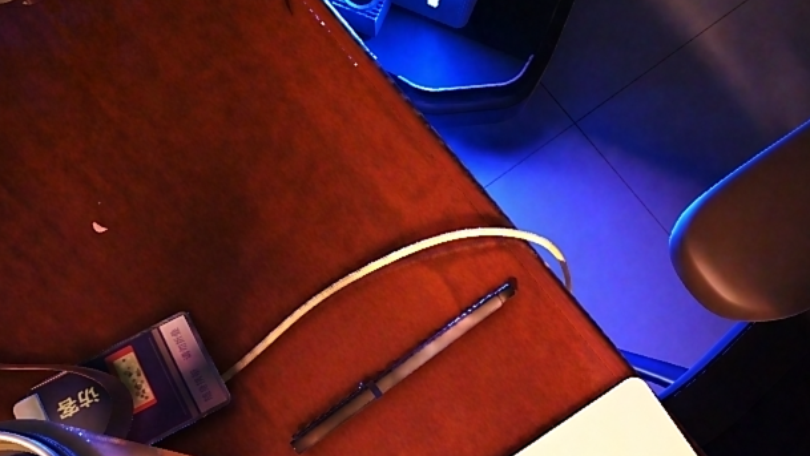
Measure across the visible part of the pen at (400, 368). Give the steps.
True span ≈ 14.7 cm
Edges: (292, 446), (513, 288)
Span in the image = sqrt((513 - 292)^2 + (446 - 288)^2) = 272 px
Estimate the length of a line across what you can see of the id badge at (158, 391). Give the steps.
True span ≈ 5.8 cm
Edges: (130, 336), (178, 429)
Span in the image = sqrt((178 - 130)^2 + (429 - 336)^2) = 105 px
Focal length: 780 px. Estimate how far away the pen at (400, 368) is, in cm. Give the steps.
Depth = focal length * true span / span in the image = 780 * 14.7 / 272 = 42.2 cm
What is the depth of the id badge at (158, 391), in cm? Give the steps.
Depth = focal length * true span / span in the image = 780 * 5.8 / 105 = 43.1 cm
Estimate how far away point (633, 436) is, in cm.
42.6
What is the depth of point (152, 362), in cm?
41.6
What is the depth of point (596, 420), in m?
0.425
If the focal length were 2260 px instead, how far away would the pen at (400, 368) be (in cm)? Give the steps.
Depth = focal length * true span / span in the image = 2260 * 14.7 / 272 = 122.1 cm
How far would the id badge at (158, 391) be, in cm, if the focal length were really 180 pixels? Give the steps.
Depth = focal length * true span / span in the image = 180 * 5.8 / 105 = 9.9 cm
